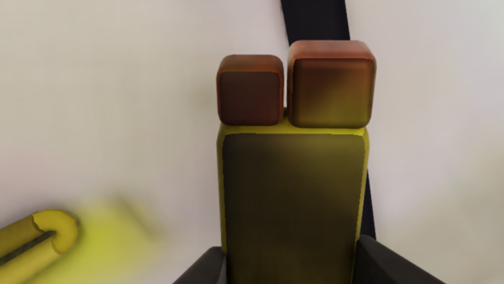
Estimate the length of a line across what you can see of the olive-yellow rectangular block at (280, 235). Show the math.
Actual size ≈ 2.2 cm
Endpoints: (221, 235), (359, 235)
Size in pixels = 359 - 221 = 138 px
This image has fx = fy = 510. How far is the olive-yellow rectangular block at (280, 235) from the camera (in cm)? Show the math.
Distance = focal length * actual size / size in pixels = 510 * 2.2 / 138 = 8.1 cm
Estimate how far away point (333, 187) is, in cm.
7.5
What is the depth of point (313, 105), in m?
0.070
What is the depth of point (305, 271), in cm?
8.3
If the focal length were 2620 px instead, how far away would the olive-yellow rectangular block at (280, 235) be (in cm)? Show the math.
Distance = focal length * actual size / size in pixels = 2620 * 2.2 / 138 = 41.8 cm
